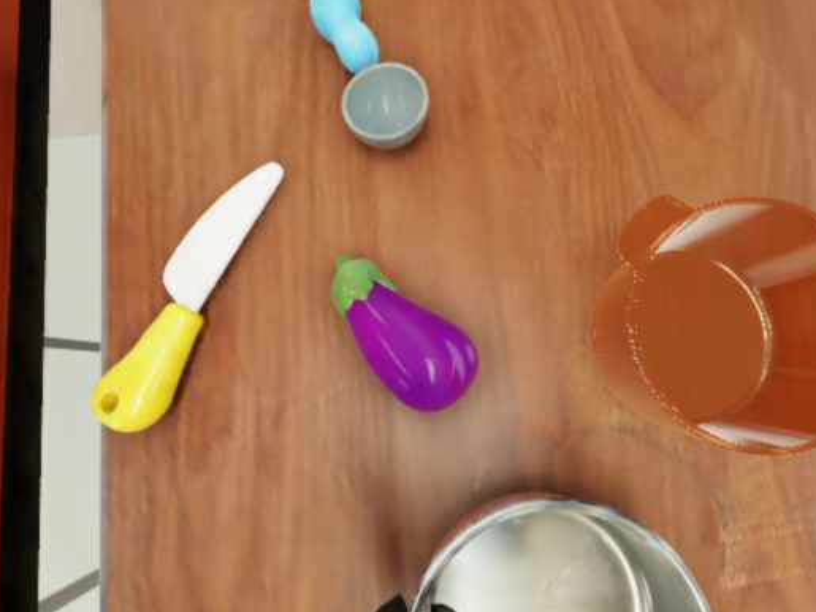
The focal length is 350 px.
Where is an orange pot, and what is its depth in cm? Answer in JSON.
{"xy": [729, 279], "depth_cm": 15.3}
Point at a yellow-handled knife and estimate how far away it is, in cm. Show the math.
Position in the image: (114, 400)
Edges: (112, 429), (269, 163)
Apparent size = √((269 - 112)² + (429 - 163)²) = 309 px
True size ≈ 12.8 cm
Distance = focal length × true size / apparent size = 350 × 12.8 / 309 = 14.5 cm
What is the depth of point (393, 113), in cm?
16.2
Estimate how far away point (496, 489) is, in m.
0.149
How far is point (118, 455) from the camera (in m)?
0.153
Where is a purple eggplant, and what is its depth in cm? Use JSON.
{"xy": [431, 373], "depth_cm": 13.1}
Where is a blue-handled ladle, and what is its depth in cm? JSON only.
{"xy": [385, 118], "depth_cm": 16.3}
